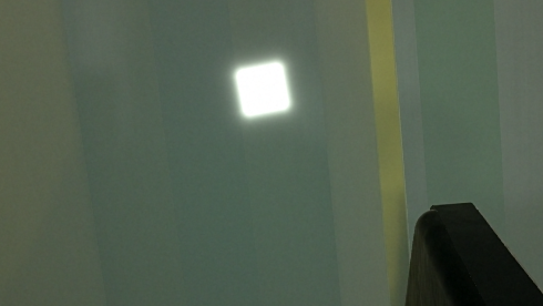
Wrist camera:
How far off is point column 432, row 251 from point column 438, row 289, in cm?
0.4 cm
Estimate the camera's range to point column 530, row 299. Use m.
0.068 m
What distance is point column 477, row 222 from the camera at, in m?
0.080 m
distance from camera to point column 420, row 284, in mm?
82 mm
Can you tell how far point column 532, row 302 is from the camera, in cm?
6.8 cm
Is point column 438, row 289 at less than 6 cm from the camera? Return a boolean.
False
